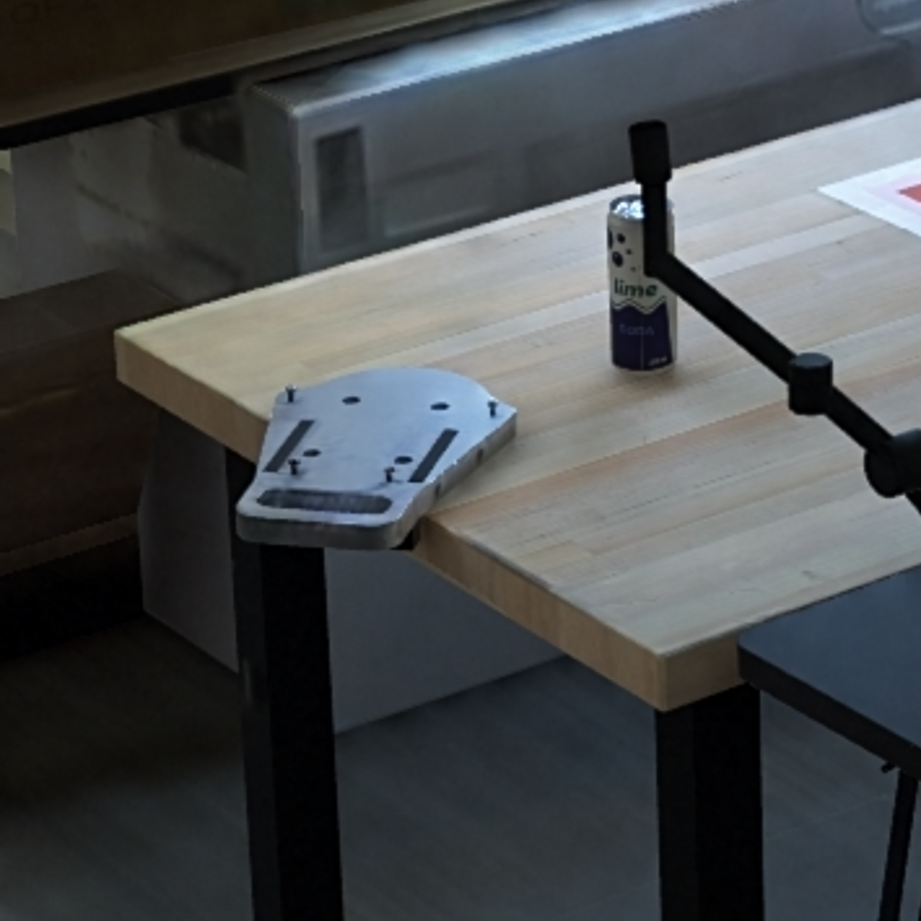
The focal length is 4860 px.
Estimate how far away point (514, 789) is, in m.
4.69
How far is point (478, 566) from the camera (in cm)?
348.7
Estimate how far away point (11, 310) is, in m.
4.82
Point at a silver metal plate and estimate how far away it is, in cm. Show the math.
Location: (369, 473)
Endpoints: (259, 454), (484, 462)
Apparent size = √((484 - 259)² + (462 - 454)²) = 225 px
Physical size ≈ 16.6 cm
Distance from the camera = focal length · physical size / apparent size = 4860 · 16.6 / 225 = 358.6 cm
